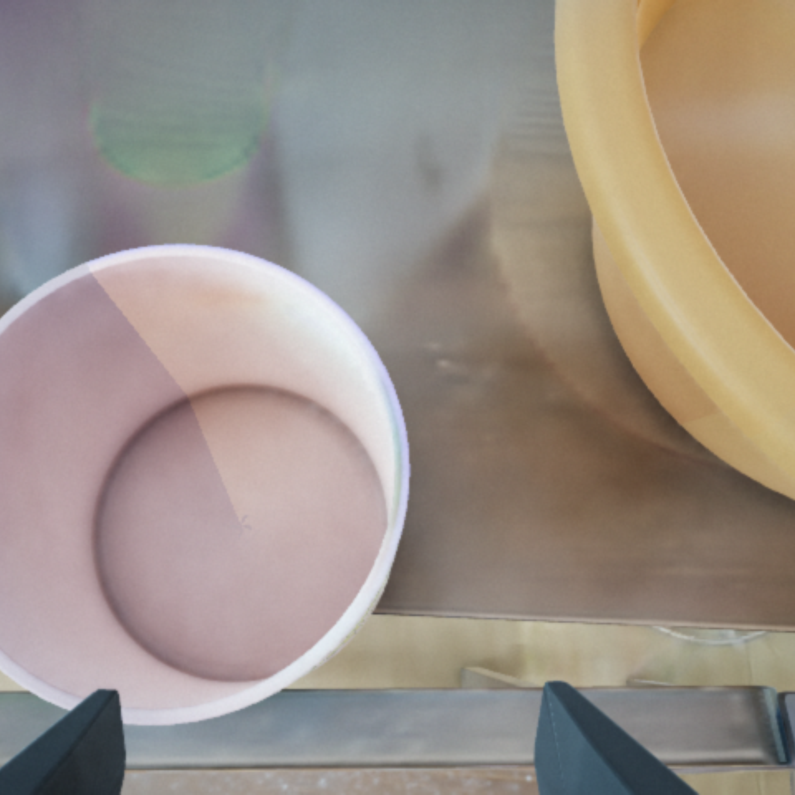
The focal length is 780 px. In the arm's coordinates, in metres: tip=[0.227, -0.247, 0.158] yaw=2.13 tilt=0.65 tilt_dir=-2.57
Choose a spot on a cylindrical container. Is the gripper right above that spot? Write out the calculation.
Cylindrical container: at (221, 505)
Spot straight below the gripper: (335, 654)
Error right in the picture ≈ -0.043 m
Error up in the picture ≈ 0.050 m
Picture right, in the arm's axes = (cos(yaw), sin(yaw)) = (cos(2.13), sin(2.13)) = (-0.531, 0.848)
Picture up, in the arm's axes = (-sin(yaw), cos(yaw)) = (-0.848, -0.531)
Move = error right * picture right + error up * picture up = -0.043 * (-0.531, 0.848) + 0.050 * (-0.848, -0.531) = (-0.020, -0.063) m
Goal = tip + move = (0.227, -0.247) + (-0.020, -0.063) = (0.207, -0.310) m
Length of the move = sqrt((-0.020)^2 + (-0.063)^2) = 0.066 m
Lined up (within 0.02 m)? 0.066 >= 0.02, so no
